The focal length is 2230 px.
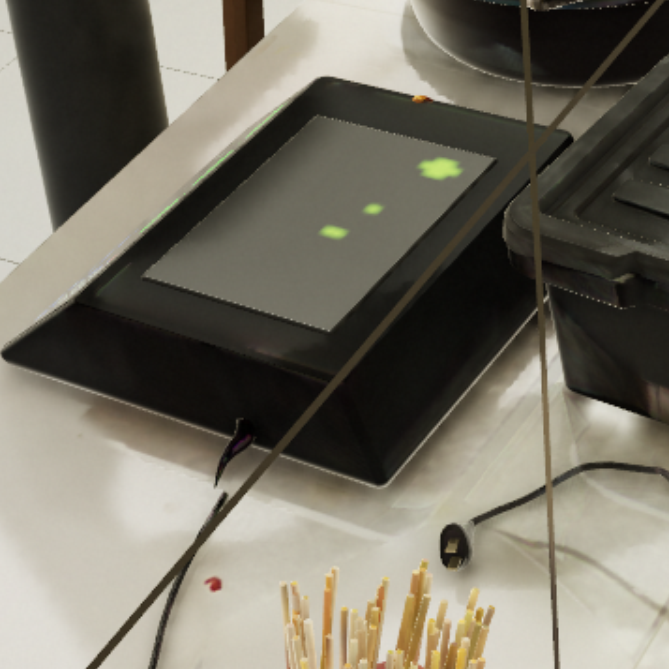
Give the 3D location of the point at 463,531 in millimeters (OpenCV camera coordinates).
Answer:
(82, 124, 1414)

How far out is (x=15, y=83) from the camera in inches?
147.85

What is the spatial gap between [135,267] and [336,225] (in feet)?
0.480

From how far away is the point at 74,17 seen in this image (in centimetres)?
197.2

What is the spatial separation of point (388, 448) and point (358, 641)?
51.7 centimetres

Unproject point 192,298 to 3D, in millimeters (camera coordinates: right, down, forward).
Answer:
(-99, -25, 1543)

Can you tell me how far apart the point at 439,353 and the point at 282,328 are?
4.39 inches

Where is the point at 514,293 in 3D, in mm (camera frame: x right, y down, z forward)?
(129, -30, 1599)

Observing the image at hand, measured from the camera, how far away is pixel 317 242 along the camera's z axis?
1579 mm

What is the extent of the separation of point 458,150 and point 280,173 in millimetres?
134

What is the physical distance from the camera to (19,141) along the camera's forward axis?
360.2 centimetres

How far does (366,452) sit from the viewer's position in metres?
1.472

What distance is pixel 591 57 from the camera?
6.045ft

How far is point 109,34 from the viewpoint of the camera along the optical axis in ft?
6.537

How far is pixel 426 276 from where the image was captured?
624 millimetres

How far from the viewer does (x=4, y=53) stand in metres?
3.843
